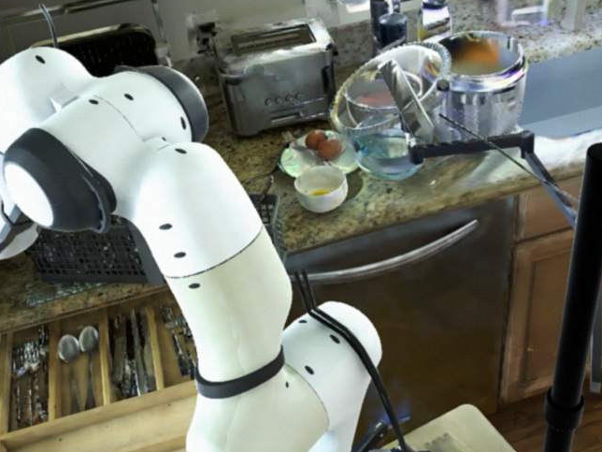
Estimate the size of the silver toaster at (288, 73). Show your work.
Real size ≈ 26.0 cm
Edges: (220, 87), (333, 64)
Apparent size = √((333 - 220)² + (87 - 64)²) = 115 px
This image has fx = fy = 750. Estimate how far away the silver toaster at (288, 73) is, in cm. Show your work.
Depth = focal length · real size / apparent size = 750 · 26.0 / 115 = 169.6 cm
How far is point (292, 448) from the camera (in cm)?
74.7
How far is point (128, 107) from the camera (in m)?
0.726
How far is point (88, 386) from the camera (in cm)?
136.2
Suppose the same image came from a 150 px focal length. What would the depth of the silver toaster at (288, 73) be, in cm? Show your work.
Depth = focal length · real size / apparent size = 150 · 26.0 / 115 = 33.9 cm
